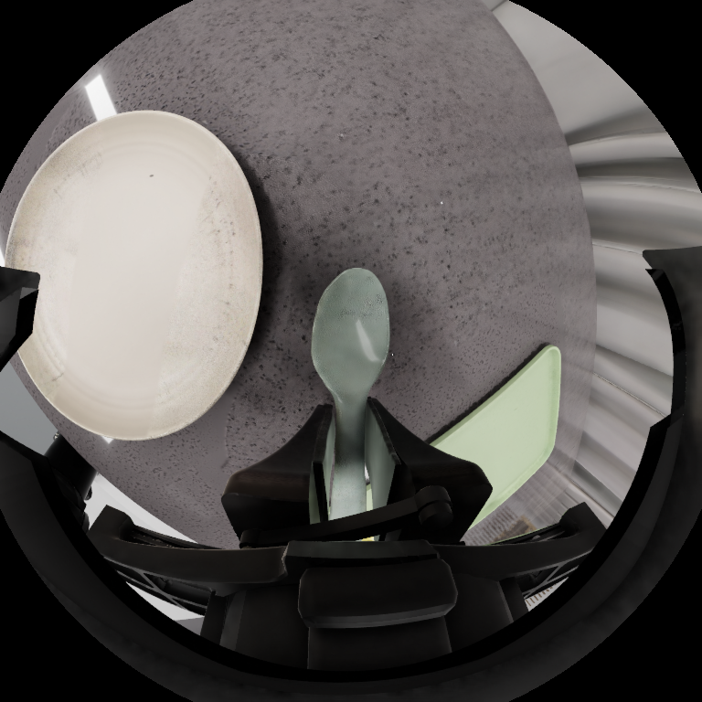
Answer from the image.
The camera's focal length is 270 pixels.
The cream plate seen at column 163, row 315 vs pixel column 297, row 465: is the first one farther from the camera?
Yes
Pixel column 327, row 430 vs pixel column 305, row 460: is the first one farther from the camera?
Yes
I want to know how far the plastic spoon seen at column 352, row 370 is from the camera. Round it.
I'd say 11 centimetres.
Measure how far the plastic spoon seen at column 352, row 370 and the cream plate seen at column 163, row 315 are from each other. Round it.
roughly 12 centimetres
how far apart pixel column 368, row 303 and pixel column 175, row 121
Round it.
My estimate is 14 centimetres.
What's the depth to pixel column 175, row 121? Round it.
Somewhere near 8 centimetres.
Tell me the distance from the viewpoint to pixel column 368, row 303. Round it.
10 centimetres.
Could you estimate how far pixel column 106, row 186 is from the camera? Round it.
Looks like 9 centimetres.
